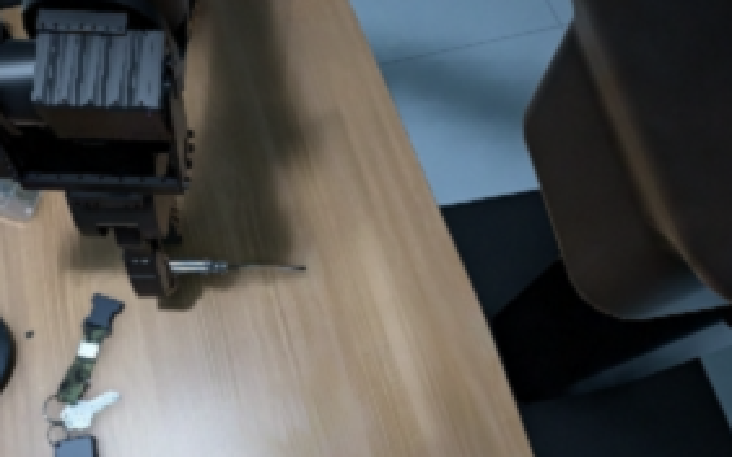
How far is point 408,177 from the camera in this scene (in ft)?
2.039

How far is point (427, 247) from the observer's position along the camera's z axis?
0.592 meters

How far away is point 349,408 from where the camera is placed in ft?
1.699

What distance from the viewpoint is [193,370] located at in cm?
51.2

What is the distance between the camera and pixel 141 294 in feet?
1.571

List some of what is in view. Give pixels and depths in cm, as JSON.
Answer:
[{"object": "key fob", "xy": [79, 453], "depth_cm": 45.9}]

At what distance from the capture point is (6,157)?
1.046ft

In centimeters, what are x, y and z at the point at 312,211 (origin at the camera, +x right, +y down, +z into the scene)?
(-5.5, -1.5, 59.2)

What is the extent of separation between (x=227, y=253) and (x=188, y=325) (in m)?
0.077

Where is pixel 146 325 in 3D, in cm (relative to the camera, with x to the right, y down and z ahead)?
(-19.7, 8.7, 52.3)

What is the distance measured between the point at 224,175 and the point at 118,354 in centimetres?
19.8

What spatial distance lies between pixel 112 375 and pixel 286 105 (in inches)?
12.47

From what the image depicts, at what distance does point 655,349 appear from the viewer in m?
0.668

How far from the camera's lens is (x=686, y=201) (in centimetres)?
26.5
